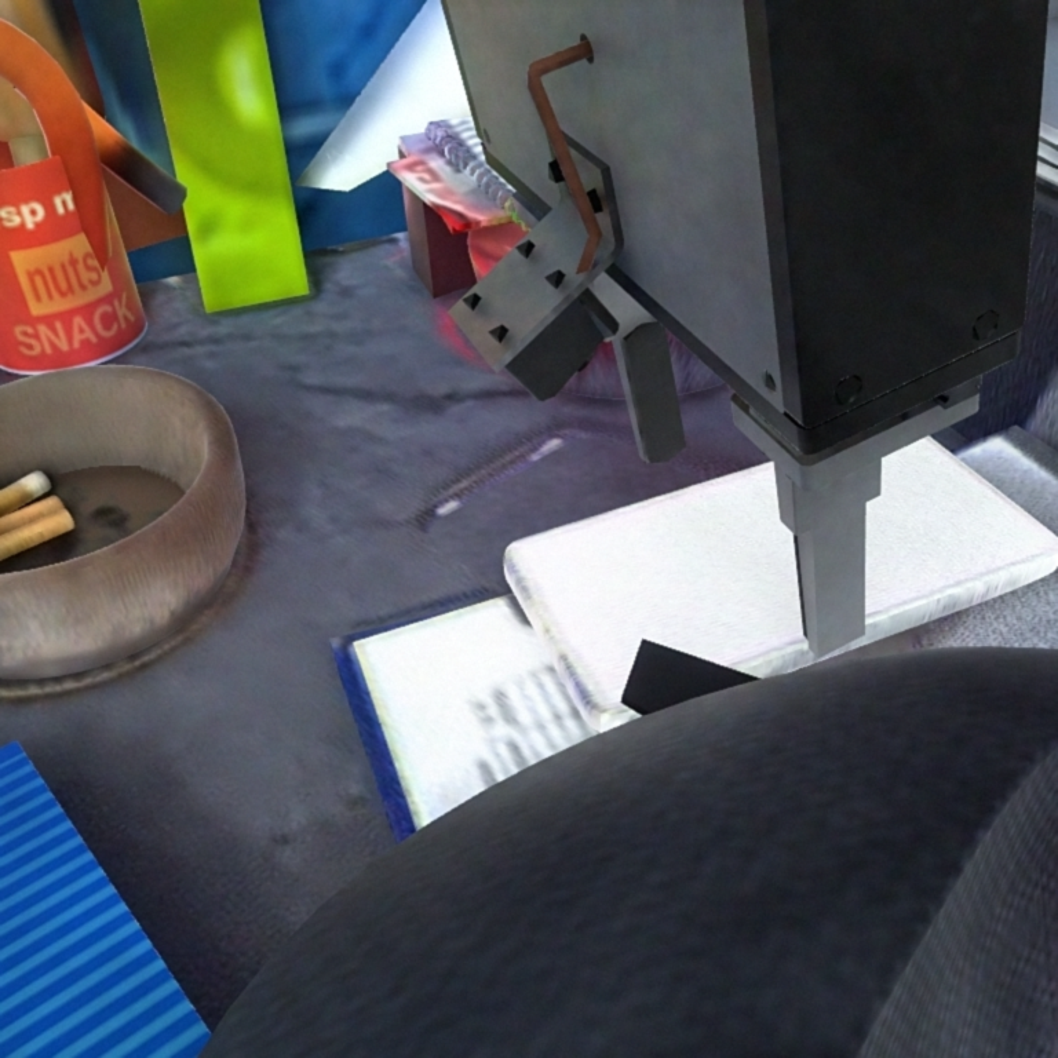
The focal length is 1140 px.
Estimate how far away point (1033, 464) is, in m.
0.35
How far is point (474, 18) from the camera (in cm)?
25.5
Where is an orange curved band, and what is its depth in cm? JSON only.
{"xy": [65, 120], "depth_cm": 41.6}
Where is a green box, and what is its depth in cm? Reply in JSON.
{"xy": [237, 109], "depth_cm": 47.0}
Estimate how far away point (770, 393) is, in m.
0.19
